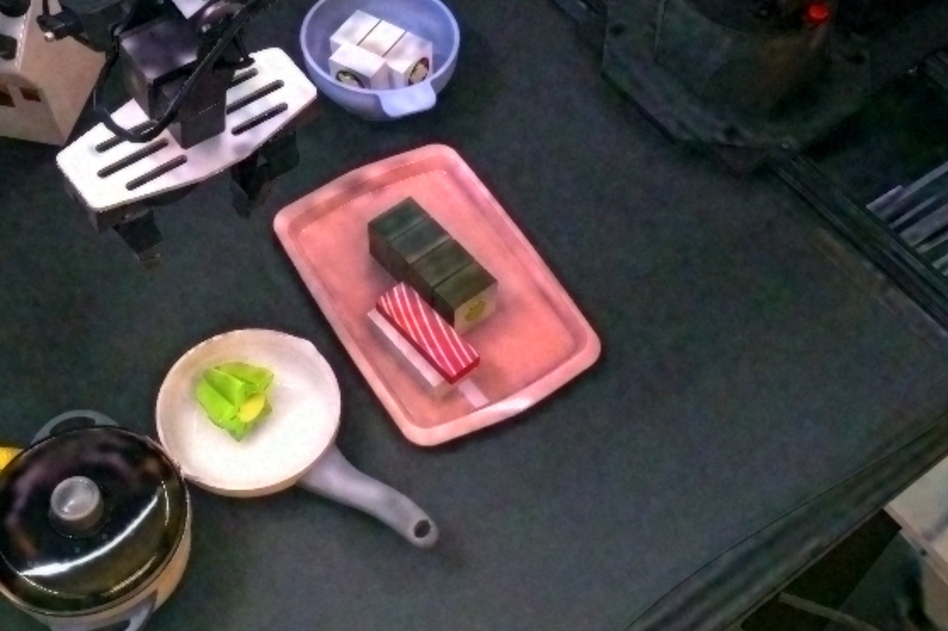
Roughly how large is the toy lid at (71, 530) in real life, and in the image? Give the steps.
Actual size ≈ 11.5 cm
Endpoints: (6, 596), (158, 445)
Apparent size = √((158 − 6)² + (596 − 445)²) = 214 px
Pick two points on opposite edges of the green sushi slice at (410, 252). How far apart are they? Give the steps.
Actual size ≈ 5.0 cm
Endpoints: (391, 276), (437, 222)
Apparent size = √((437 − 391)² + (276 − 222)²) = 71 px
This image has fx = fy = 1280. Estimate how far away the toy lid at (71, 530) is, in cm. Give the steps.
Distance = focal length × actual size / apparent size = 1280 × 11.5 / 214 = 68.8 cm
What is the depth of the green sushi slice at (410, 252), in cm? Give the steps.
Distance = focal length × actual size / apparent size = 1280 × 5.0 / 71 = 90.1 cm
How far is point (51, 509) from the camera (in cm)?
71.4
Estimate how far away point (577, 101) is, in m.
0.99
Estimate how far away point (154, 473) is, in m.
0.73
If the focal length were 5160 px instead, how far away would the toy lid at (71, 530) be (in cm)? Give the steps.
Distance = focal length × actual size / apparent size = 5160 × 11.5 / 214 = 277.3 cm
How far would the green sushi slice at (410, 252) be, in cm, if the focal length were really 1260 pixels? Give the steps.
Distance = focal length × actual size / apparent size = 1260 × 5.0 / 71 = 88.7 cm
